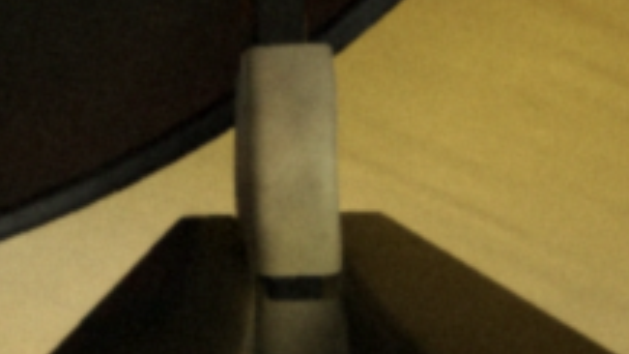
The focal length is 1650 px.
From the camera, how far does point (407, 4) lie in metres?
0.19

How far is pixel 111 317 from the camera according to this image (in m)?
0.09

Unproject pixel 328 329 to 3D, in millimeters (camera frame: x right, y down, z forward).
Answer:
(1, 9, 97)

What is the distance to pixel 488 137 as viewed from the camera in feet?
0.65

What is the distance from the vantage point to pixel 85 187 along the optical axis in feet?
0.39

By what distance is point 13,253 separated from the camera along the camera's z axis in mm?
196

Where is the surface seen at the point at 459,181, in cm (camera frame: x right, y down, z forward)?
(1.7, 0.0, 19.9)

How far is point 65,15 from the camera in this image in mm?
142

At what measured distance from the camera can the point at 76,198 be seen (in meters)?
0.12

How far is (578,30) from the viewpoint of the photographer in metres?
0.19

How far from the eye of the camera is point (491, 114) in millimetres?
196

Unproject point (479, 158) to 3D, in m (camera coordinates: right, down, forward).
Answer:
(0.019, -0.002, 0.198)

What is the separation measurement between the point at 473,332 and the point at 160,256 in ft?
0.07

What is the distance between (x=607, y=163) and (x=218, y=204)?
0.05 meters
